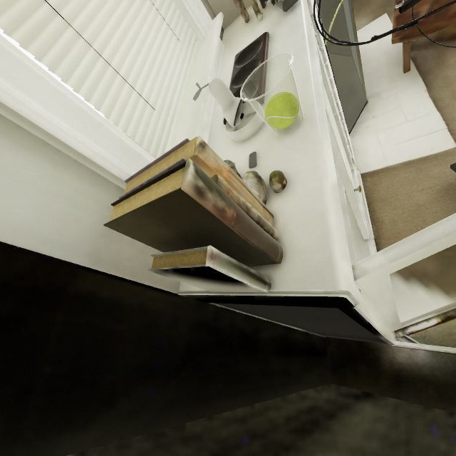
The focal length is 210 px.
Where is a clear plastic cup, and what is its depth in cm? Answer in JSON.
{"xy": [273, 94], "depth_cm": 34.1}
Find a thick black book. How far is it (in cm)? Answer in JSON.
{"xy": [205, 221], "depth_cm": 22.7}
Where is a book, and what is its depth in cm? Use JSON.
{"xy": [179, 266], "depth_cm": 25.2}
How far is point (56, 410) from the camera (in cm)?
25.5
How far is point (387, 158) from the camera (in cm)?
138.9
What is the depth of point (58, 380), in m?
0.261
